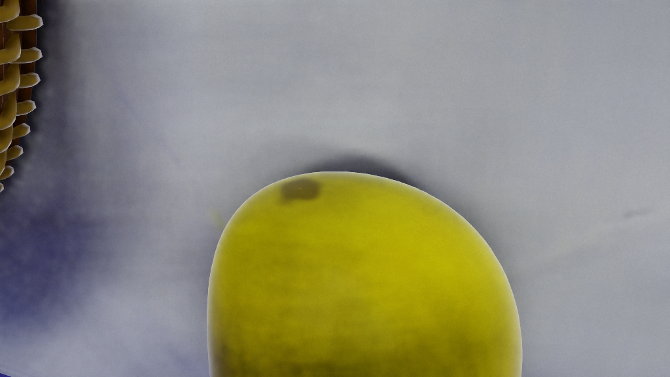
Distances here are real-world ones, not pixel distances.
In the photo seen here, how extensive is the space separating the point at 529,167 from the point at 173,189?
0.085 m

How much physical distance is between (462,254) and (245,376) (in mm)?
40

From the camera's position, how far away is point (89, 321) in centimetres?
15.3

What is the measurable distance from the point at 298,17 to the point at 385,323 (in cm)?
6.2

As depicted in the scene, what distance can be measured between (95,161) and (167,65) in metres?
0.035

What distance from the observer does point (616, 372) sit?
12.5 cm

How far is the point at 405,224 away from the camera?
7.6 centimetres

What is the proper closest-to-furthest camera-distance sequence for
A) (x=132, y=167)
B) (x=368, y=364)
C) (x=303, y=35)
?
(x=368, y=364) → (x=303, y=35) → (x=132, y=167)

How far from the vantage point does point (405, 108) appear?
4.02 inches

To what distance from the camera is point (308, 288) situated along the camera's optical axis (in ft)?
0.234

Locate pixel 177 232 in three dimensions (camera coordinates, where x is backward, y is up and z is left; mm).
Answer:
(-129, -12, 42)

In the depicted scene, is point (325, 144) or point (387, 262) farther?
point (325, 144)

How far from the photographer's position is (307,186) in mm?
81

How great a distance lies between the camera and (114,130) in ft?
0.386

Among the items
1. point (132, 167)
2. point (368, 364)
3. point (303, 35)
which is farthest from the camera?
point (132, 167)

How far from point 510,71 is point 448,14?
0.055 feet

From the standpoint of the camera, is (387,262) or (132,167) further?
(132,167)

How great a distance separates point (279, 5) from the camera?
0.097 meters

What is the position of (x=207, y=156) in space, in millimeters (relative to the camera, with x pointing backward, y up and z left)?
(-116, 8, 31)

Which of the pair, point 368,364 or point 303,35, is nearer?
point 368,364

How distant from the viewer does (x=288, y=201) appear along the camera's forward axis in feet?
0.257

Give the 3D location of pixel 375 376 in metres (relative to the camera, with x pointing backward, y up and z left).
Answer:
(-0.071, -0.028, -0.006)

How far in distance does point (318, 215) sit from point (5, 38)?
0.248ft
